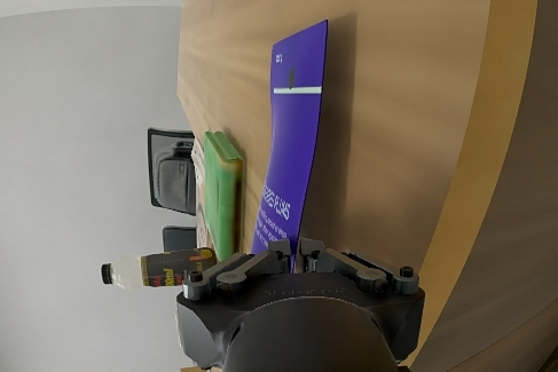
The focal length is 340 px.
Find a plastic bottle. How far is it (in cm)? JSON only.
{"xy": [132, 279], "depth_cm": 57.4}
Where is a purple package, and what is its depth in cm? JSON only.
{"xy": [291, 183], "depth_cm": 22.2}
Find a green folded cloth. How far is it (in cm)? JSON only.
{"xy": [224, 204], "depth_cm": 42.9}
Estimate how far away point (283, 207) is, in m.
0.23
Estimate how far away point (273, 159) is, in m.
0.27
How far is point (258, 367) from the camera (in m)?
0.06
